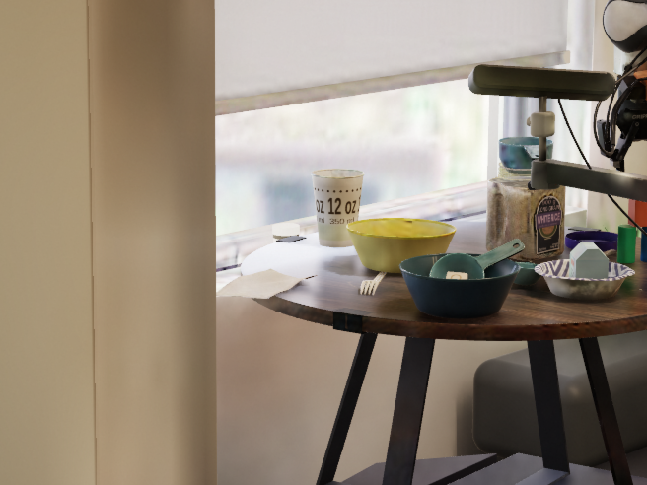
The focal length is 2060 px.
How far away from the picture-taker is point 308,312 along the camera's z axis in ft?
9.996

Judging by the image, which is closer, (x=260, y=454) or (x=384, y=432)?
(x=260, y=454)

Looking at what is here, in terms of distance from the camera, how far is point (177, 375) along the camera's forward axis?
1.491 meters

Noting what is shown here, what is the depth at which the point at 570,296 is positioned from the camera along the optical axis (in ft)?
10.146

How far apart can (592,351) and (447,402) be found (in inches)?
52.11

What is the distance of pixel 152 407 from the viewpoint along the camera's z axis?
1478 mm

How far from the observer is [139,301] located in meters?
1.453

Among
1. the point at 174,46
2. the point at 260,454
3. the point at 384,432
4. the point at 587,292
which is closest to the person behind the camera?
the point at 174,46

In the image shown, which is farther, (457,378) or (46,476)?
(457,378)

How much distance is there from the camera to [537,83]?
2.467 metres

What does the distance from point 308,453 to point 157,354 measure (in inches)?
108.87

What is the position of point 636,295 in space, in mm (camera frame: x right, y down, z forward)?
(475, 80, 3123)

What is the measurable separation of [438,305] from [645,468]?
1.577 m

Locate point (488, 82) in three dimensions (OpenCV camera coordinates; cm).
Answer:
(19.7, -19.1, 246.0)

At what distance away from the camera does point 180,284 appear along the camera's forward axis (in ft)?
4.859

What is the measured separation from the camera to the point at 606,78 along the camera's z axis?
8.133ft

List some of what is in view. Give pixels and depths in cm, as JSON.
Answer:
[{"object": "green cylinder", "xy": [623, 252], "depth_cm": 333.7}, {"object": "patterned dish", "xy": [608, 286], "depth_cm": 308.2}, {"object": "yellow bowl", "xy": [373, 242], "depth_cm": 322.6}, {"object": "dark teal large bowl", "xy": [454, 301], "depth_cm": 293.8}, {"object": "beige square sheet", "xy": [245, 287], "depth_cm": 316.8}, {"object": "cup", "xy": [339, 182], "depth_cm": 341.8}]

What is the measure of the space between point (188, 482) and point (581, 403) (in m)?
2.868
